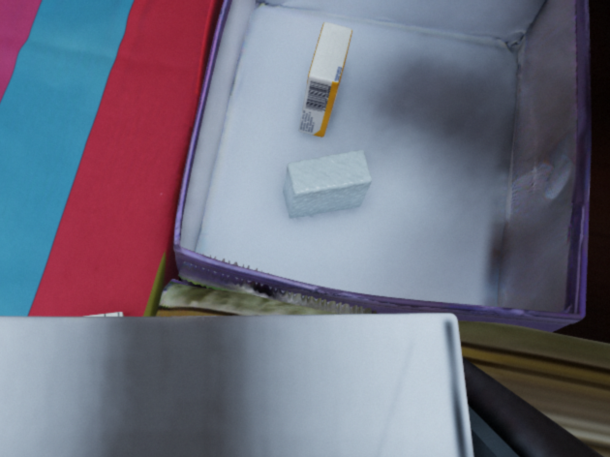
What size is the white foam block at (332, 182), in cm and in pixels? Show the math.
Physical size ≈ 7.0 cm
Edges: (282, 191), (371, 176)
Size in pixels = √((371 - 282)² + (191 - 176)²) = 90 px
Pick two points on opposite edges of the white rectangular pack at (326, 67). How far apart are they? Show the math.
Physical size ≈ 8.7 cm
Edges: (310, 134), (337, 24)
Size in pixels = √((337 - 310)² + (134 - 24)²) = 113 px
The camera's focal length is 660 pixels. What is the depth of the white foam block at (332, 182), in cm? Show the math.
Depth = focal length × physical size / size in pixels = 660 × 7.0 / 90 = 51.3 cm
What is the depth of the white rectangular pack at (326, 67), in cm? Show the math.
Depth = focal length × physical size / size in pixels = 660 × 8.7 / 113 = 50.8 cm
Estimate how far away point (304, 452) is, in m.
0.062
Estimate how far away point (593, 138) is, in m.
1.031
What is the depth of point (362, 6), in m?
0.566
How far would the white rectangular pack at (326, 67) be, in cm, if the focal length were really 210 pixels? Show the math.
Depth = focal length × physical size / size in pixels = 210 × 8.7 / 113 = 16.2 cm
